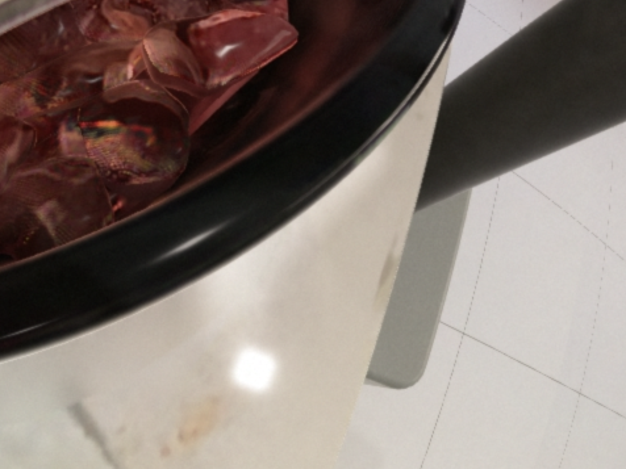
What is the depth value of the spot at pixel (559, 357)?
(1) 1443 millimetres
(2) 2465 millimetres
(1) 1443 millimetres
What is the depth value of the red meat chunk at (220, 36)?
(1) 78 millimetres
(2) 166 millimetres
(2) 166 millimetres
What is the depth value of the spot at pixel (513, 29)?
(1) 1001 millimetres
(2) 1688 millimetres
(2) 1688 millimetres
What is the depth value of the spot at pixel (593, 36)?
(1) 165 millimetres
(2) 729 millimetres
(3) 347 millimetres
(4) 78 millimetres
(3) 347 millimetres
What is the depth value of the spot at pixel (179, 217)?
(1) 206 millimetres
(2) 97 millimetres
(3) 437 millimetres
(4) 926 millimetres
(2) 97 millimetres
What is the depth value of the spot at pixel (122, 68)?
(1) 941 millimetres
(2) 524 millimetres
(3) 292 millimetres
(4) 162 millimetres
(4) 162 millimetres
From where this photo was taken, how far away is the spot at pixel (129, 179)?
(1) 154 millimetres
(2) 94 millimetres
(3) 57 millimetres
(1) 154 millimetres
